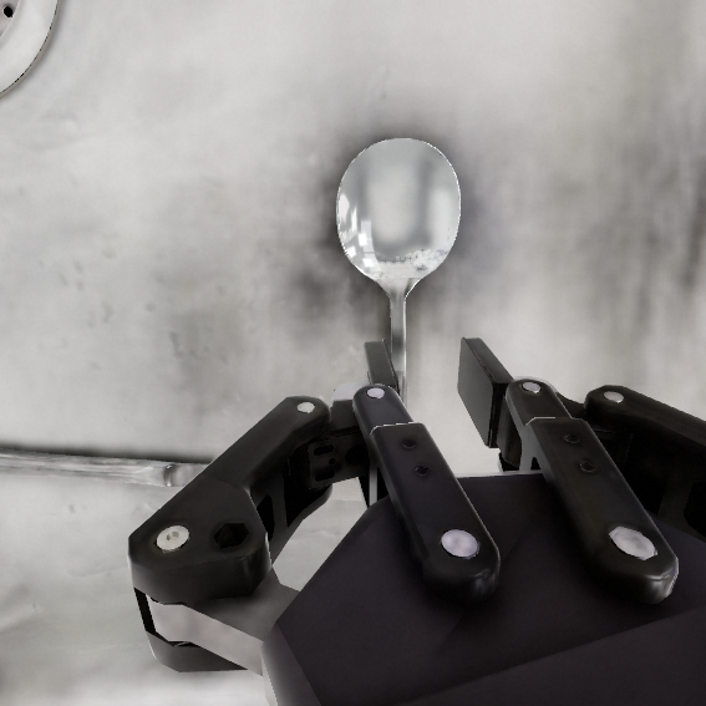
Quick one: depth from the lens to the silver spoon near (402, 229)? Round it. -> 7 inches.
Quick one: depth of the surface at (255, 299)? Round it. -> 7 inches.
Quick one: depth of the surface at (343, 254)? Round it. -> 7 inches.
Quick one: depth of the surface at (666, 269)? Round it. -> 7 inches.
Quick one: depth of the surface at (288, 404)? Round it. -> 5 inches.
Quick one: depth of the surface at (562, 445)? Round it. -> 4 inches.
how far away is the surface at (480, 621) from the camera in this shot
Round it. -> 3 inches.
